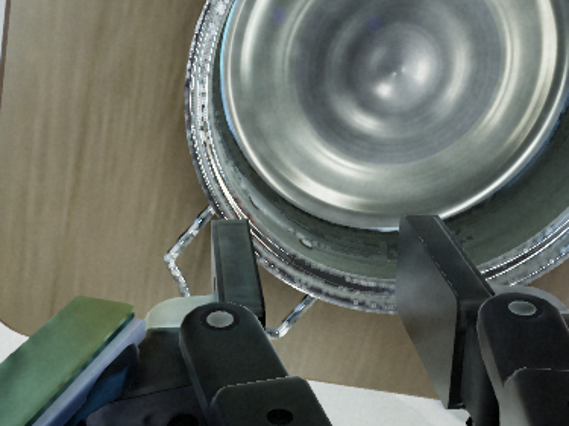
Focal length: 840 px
How far does the camera sit from the silver pot at (407, 88)? Measure in cm. Answer in a sentence.
Answer: The camera is 20.3 cm from the silver pot at (407, 88).
Depth estimate for the spot at pixel (469, 97), please. Measure in cm. Tell me briefly.
Answer: Depth: 20.5 cm.
Tell me how far into the scene the spot at pixel (272, 220) sits, measured from the camera. Measure in cm. Tell me briefly.
Answer: Approximately 19.8 cm.
When you look at this picture and think about how far things are from the camera, which would you say is nearer, the spot at pixel (364, 213) or the spot at pixel (458, 296)? Answer in a sentence.
Answer: The spot at pixel (458, 296) is nearer.
For this image, is the camera closer to the spot at pixel (132, 322) or not, when compared with the spot at pixel (484, 3)? (Y/N)
Answer: Y.
i need the depth for the spot at pixel (132, 23)
Measure in cm. Tell me briefly.
Answer: 19.2 cm or so.
Roughly how far is the spot at pixel (469, 97) from the silver pot at (407, 88) in the actual scene? Measure in cm. Answer in a sentence.
Answer: That's roughly 1.5 cm.
